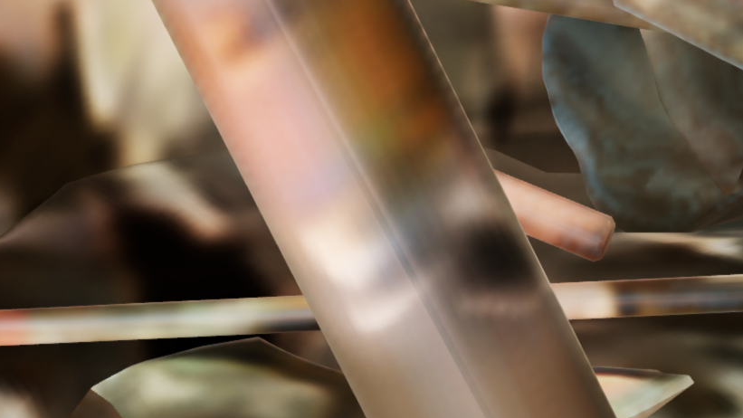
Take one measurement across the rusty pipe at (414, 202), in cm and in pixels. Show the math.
True size ≈ 3.6 cm
Edges: (288, 267), (490, 163)
Apparent size = √((490 - 288)² + (267 - 163)²) = 227 px
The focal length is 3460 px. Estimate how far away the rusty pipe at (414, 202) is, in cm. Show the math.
Distance = focal length · true size / apparent size = 3460 · 3.6 / 227 = 54.9 cm
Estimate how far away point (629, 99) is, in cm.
75.0
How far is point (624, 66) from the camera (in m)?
0.750
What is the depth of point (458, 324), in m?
0.541
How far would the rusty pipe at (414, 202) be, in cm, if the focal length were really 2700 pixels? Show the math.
Distance = focal length · true size / apparent size = 2700 · 3.6 / 227 = 42.8 cm
